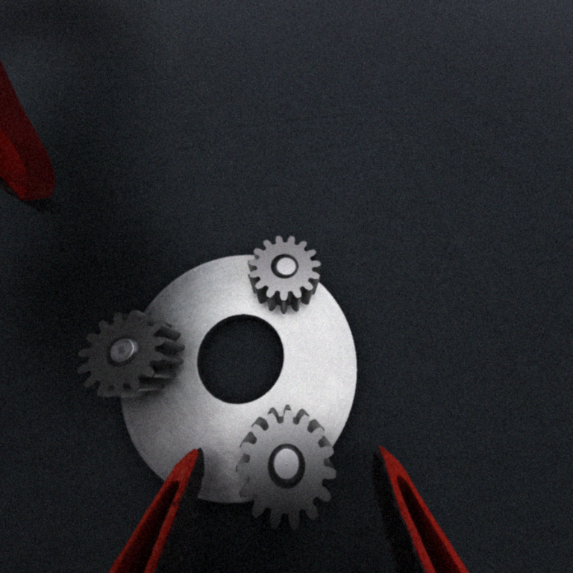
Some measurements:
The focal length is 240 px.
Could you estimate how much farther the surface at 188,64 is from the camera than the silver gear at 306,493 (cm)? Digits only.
17.2
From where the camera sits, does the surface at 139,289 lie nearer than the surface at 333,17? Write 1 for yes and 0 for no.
1
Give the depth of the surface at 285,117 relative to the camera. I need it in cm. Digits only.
23.6
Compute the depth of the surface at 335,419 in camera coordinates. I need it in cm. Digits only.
12.9
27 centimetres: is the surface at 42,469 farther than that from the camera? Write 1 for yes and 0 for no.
0
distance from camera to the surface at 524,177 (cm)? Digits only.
21.0
